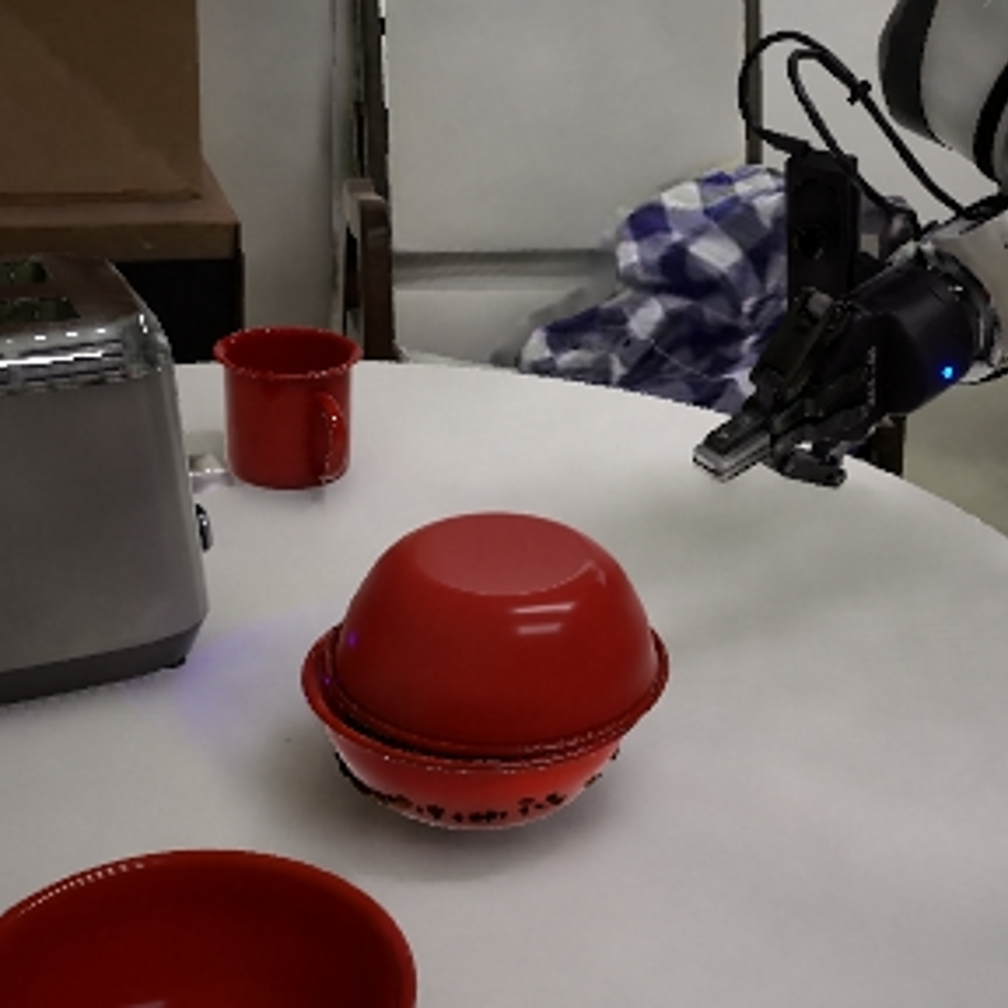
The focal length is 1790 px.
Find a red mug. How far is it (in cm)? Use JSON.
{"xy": [278, 365], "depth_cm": 118.8}
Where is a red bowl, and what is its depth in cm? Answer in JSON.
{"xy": [565, 621], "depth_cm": 79.2}
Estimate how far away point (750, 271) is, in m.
1.976
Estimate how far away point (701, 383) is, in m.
1.758
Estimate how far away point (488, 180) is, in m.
2.000
